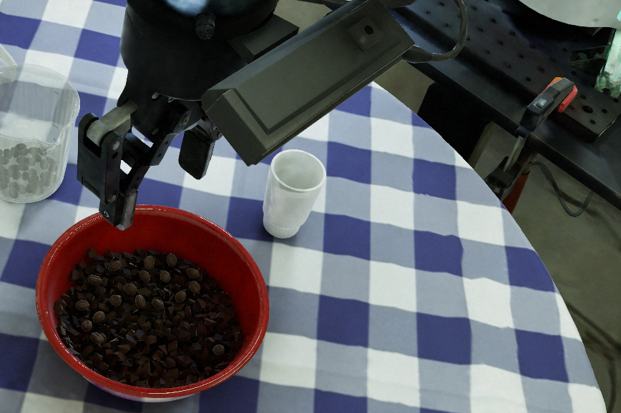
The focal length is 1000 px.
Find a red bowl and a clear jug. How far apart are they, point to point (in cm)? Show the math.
Red bowl: pixel (149, 231), depth ≈ 75.4 cm
Clear jug: pixel (24, 117), depth ≈ 81.5 cm
Gap in the image plane ≈ 14.1 cm
Depth gap = 81.5 − 75.4 = 6.1 cm
Total distance = √(gap in the image plane² + depth gap²) = √(14.1² + 6.1²) = 15.4 cm
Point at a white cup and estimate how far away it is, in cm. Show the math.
Pixel: (287, 214)
Edges: (281, 237), (303, 150)
Size in pixels = √((303 − 281)² + (237 − 150)²) = 90 px
Actual size ≈ 7.6 cm
Distance = focal length × actual size / size in pixels = 1000 × 7.6 / 90 = 84.4 cm
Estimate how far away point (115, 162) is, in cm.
56.8
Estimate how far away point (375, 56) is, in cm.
54.0
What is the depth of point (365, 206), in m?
0.866
